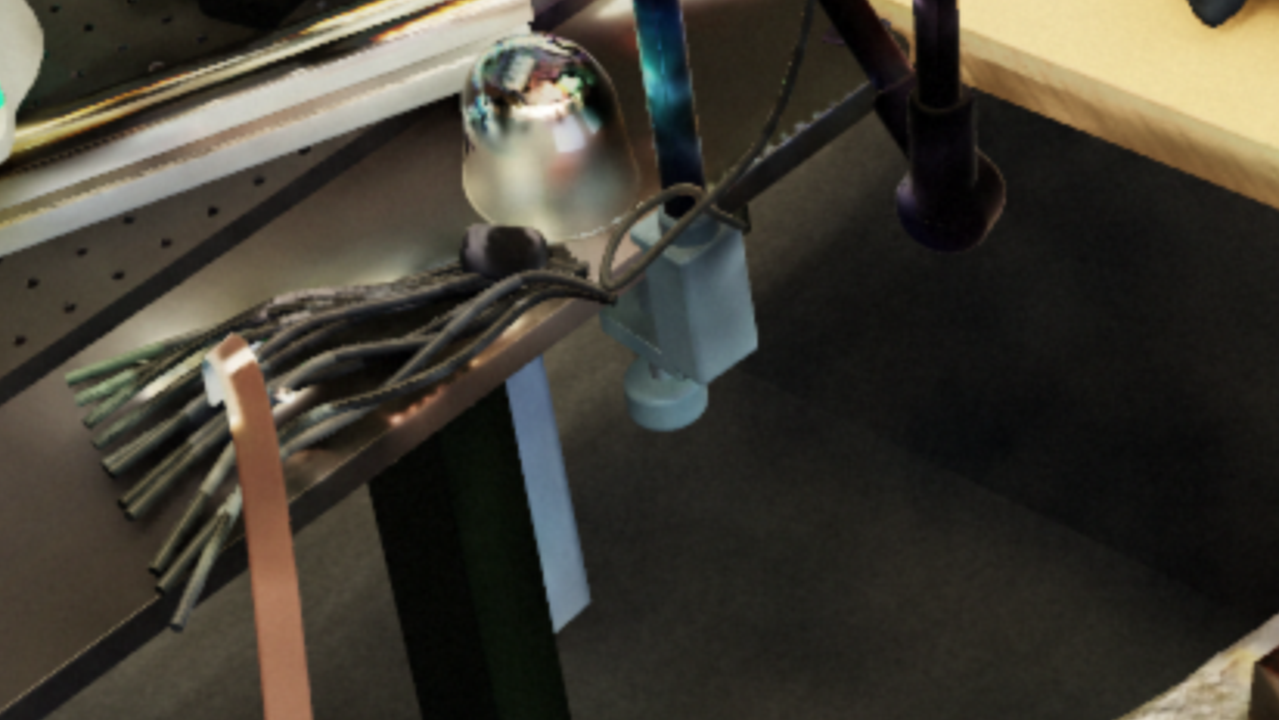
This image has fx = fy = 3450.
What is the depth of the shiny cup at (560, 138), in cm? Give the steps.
Actual span: about 6.9 cm
Edges: (462, 138), (627, 138)
Span in the image = 627 - 462 = 165 px
Depth = focal length * actual span / span in the image = 3450 * 6.9 / 165 = 144.3 cm
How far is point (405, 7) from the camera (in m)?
1.488
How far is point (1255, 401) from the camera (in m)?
2.519
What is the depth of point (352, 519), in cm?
252.2
